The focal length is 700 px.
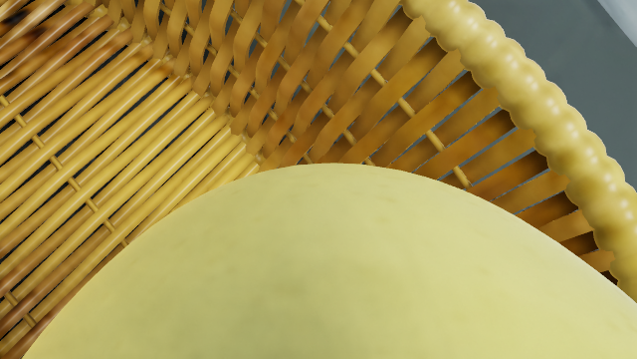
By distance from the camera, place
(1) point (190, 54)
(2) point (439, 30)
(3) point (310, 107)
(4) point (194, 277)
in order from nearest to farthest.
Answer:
(4) point (194, 277) < (2) point (439, 30) < (3) point (310, 107) < (1) point (190, 54)

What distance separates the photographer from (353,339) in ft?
0.166

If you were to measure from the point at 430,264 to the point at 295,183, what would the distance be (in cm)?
1.7

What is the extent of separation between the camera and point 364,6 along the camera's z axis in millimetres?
116

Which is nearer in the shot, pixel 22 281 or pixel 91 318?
pixel 91 318

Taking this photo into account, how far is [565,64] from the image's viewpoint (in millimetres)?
223

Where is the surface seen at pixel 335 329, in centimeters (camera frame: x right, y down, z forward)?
(0.1, 1.1, 5.1)

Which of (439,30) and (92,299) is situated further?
(439,30)

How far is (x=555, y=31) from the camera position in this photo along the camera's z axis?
0.226 metres

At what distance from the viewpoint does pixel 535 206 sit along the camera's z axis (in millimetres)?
114

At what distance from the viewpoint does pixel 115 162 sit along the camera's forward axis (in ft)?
0.523

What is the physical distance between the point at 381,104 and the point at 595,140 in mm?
37

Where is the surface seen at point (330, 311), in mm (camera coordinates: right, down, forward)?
(1, 10, 52)

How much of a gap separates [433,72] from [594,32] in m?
0.141

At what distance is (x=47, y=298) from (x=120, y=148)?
3.7 cm

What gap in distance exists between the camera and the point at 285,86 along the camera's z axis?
141 millimetres

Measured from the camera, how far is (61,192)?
156mm

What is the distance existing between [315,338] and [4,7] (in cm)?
14.0

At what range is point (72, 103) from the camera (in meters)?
0.160

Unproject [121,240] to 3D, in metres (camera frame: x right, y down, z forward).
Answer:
(-0.044, 0.014, 0.156)

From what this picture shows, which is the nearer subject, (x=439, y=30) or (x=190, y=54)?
(x=439, y=30)

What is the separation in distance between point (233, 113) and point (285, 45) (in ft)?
0.129

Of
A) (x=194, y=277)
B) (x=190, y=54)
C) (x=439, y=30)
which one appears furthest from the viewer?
(x=190, y=54)
